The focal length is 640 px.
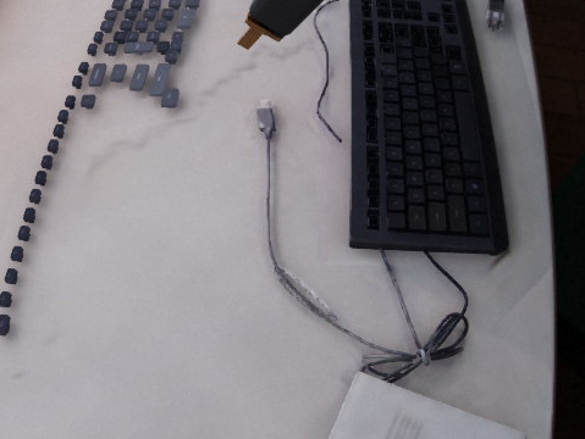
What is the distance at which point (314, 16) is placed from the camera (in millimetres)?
756

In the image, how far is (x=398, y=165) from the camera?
0.61m

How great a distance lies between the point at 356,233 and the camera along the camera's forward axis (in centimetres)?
57.0

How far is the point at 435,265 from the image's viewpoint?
0.57 metres

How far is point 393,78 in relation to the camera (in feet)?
2.19

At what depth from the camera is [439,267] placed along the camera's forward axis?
0.57 meters

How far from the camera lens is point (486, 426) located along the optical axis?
0.46m
